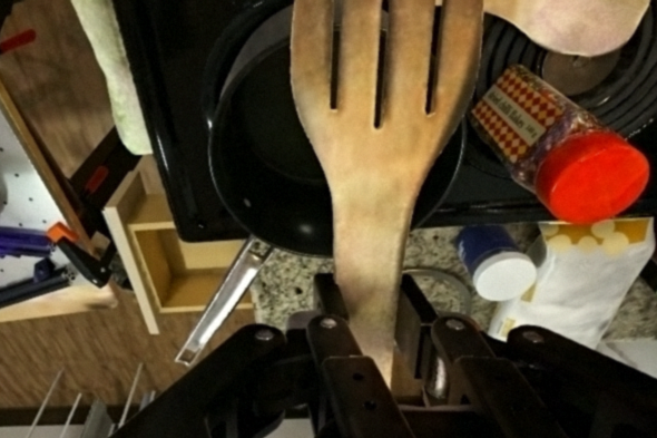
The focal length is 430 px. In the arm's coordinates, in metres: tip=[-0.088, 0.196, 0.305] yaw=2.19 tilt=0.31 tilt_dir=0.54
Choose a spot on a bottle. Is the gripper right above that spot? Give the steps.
Bottle: pixel (538, 109)
Where the gripper would land: (320, 87)
Error right in the image: about 0.149 m
Error up in the image: about 0.011 m (as if seen from straight overhead; perspective puts the point's pixel below the landing spot)
Image right, in the arm's axes = (cos(yaw), sin(yaw)) = (cos(2.19), sin(2.19)) = (-0.580, 0.814)
Image up, in the arm's axes = (-sin(yaw), cos(yaw)) = (-0.814, -0.580)
Move = error right * image right + error up * image up = 0.149 * (-0.580, 0.814) + 0.011 * (-0.814, -0.580) = (-0.095, 0.115) m
Target = tip + move = (-0.088, 0.196) + (-0.095, 0.115) = (-0.183, 0.311) m
Length of the move = sqrt((-0.095)^2 + 0.115^2) = 0.149 m
Lined up (within 0.02 m)? 0.149 >= 0.02, so no
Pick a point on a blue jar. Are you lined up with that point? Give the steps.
Blue jar: pixel (477, 252)
Where the gripper would land: (320, 87)
Error right in the image: about 0.196 m
Error up in the image: about -0.191 m
Image right, in the arm's axes = (cos(yaw), sin(yaw)) = (cos(2.19), sin(2.19)) = (-0.580, 0.814)
Image up, in the arm's axes = (-sin(yaw), cos(yaw)) = (-0.814, -0.580)
Move = error right * image right + error up * image up = 0.196 * (-0.580, 0.814) + (-0.191) * (-0.814, -0.580) = (0.042, 0.270) m
Target = tip + move = (-0.088, 0.196) + (0.042, 0.270) = (-0.046, 0.466) m
Length of the move = sqrt(0.042^2 + 0.270^2) = 0.273 m
Lined up (within 0.02 m)? 0.273 >= 0.02, so no
